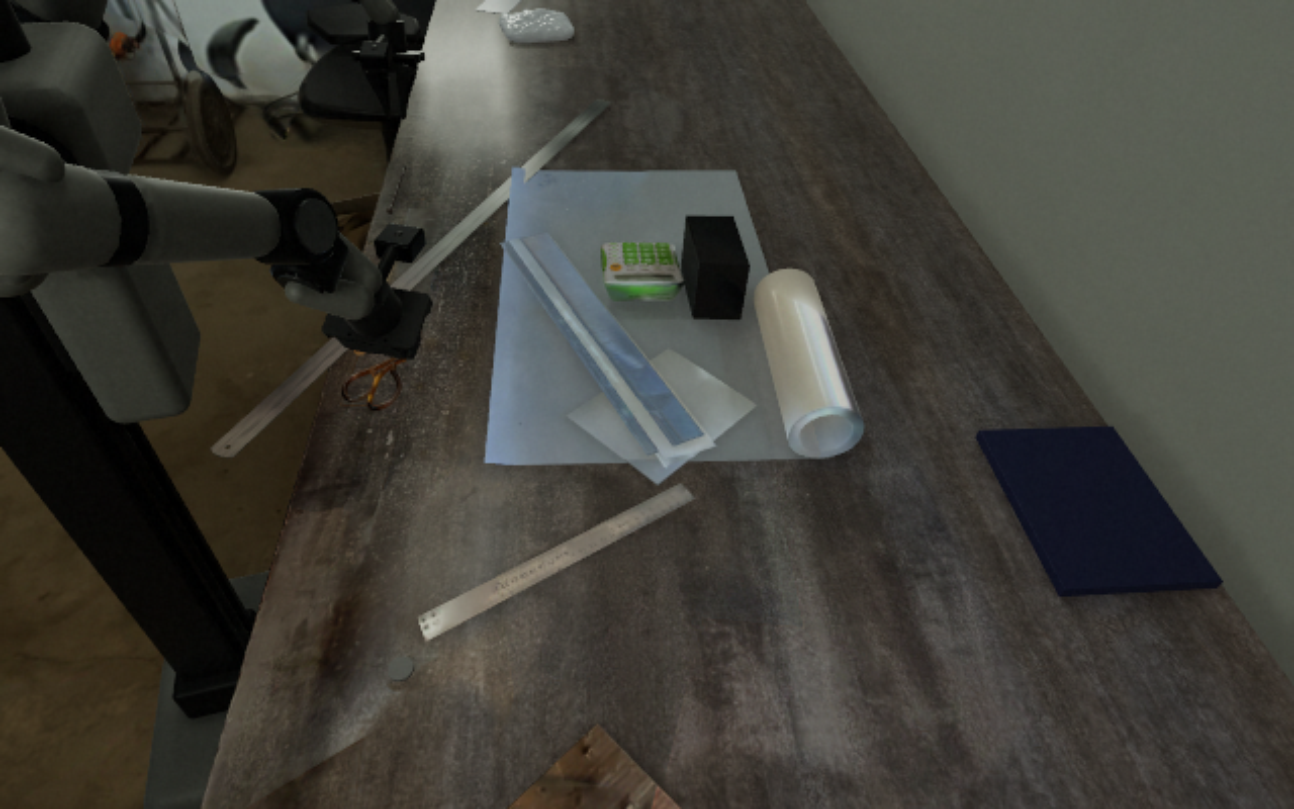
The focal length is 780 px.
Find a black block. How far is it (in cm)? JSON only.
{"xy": [712, 265], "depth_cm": 100.0}
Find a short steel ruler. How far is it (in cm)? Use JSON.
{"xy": [650, 514], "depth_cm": 82.0}
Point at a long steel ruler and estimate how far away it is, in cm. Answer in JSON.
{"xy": [328, 354], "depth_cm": 97.1}
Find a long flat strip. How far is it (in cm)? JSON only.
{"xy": [555, 270], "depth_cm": 111.7}
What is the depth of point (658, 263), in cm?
110.8
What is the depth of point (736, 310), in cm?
105.1
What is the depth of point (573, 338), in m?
1.008
